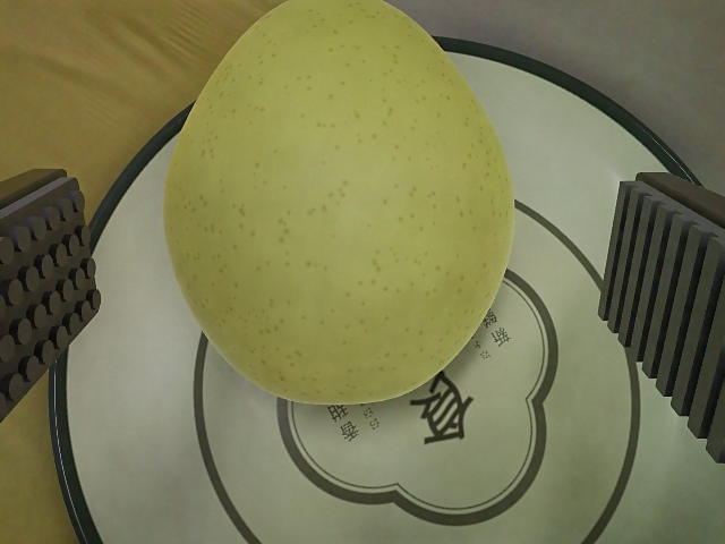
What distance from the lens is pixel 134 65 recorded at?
192 mm

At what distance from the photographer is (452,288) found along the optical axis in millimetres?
110

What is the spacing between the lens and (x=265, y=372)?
0.117m

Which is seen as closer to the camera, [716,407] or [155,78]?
[716,407]

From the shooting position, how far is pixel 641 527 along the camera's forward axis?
152 millimetres

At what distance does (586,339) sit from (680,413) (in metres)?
0.099

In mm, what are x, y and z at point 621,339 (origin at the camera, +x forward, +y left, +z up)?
(89, -37, -10)

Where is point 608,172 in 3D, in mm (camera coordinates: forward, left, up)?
(177, -71, 28)

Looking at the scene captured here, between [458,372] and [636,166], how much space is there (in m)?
0.077

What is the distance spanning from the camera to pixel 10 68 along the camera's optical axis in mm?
189

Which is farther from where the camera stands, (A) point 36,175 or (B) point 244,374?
(B) point 244,374

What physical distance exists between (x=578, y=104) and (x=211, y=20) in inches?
4.60

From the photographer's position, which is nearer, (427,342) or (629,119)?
(427,342)

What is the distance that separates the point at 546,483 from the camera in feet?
0.517

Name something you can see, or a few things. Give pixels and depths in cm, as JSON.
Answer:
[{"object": "yellow pear", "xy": [322, 117], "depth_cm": 10.2}]

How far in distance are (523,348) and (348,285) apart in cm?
8.2

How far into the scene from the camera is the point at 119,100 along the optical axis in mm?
188

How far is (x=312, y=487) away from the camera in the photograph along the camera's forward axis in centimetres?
15.4
